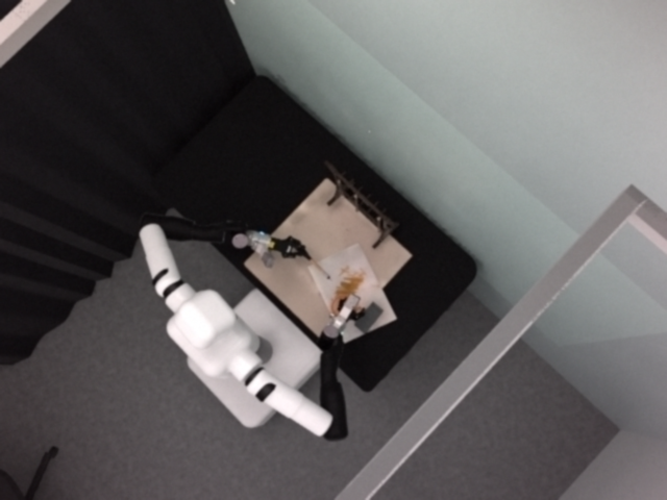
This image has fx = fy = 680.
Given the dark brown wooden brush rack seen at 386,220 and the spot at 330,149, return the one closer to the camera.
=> dark brown wooden brush rack seen at 386,220
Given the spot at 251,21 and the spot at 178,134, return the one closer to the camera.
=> spot at 251,21
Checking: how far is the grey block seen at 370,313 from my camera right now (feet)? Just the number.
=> 9
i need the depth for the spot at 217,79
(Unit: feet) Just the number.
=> 10
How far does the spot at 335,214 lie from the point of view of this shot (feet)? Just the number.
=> 9
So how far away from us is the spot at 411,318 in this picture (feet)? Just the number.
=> 9
